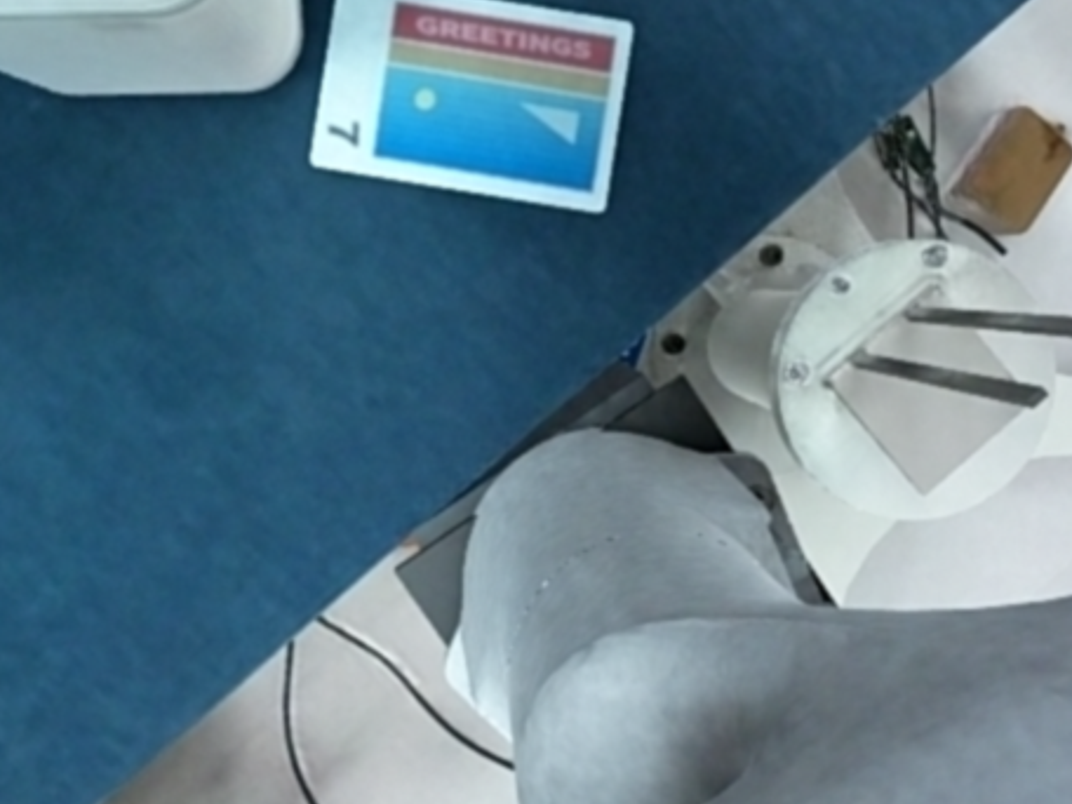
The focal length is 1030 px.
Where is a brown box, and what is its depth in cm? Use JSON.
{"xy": [988, 175], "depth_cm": 116.5}
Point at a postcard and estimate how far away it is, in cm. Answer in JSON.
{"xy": [546, 130], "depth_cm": 49.3}
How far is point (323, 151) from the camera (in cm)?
48.8
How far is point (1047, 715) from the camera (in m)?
0.16
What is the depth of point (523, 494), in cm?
46.9
